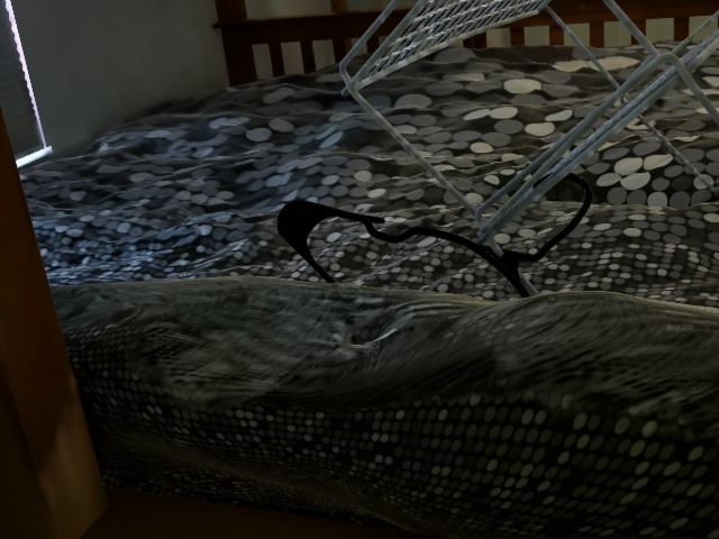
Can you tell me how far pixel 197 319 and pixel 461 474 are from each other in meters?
0.167

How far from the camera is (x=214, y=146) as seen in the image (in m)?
1.820

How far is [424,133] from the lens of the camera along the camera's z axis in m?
1.719

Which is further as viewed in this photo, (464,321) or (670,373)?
(464,321)

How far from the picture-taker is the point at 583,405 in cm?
35.3

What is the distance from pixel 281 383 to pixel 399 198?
3.026ft

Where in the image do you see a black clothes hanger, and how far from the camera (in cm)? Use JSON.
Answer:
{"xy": [300, 224], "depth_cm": 88.8}

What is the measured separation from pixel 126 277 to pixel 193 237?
11.1 cm

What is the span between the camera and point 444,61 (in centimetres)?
225.4

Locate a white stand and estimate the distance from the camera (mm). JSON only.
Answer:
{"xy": [369, 65], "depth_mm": 805}

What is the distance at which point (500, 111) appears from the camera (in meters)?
1.730

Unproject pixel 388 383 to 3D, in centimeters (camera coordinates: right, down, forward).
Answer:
(1.3, 5.1, 40.5)

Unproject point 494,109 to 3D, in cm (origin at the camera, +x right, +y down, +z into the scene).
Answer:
(26.3, -31.1, 174.3)

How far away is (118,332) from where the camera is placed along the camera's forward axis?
469mm

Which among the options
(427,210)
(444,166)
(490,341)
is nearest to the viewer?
(490,341)

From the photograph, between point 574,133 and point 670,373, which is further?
point 574,133

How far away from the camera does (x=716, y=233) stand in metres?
1.095

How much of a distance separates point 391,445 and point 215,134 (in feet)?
5.107

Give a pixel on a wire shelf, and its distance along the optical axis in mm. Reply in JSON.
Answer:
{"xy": [680, 72], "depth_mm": 679}

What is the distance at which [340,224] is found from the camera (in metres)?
1.266
